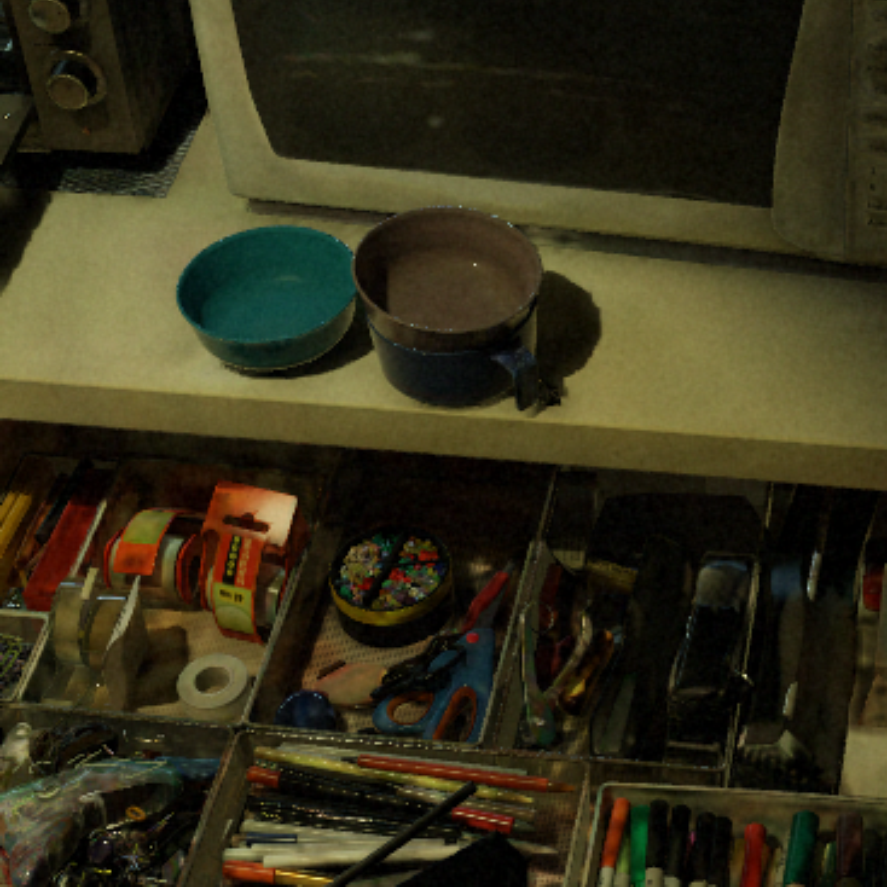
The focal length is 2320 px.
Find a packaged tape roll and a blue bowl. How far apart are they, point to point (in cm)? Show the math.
Packaged tape roll: pixel (228, 583), depth ~ 155.0 cm
Blue bowl: pixel (298, 274), depth ~ 152.5 cm
Offset across the image ~ 21.2 cm
Depth offset = 155.0 - 152.5 = 2.5 cm
Total distance = sqrt(offset across the image**2 + depth offset**2) = sqrt(21.2**2 + 2.5**2) = 21.3 cm
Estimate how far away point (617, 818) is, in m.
1.410
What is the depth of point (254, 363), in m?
1.449
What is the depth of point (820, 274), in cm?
151.6
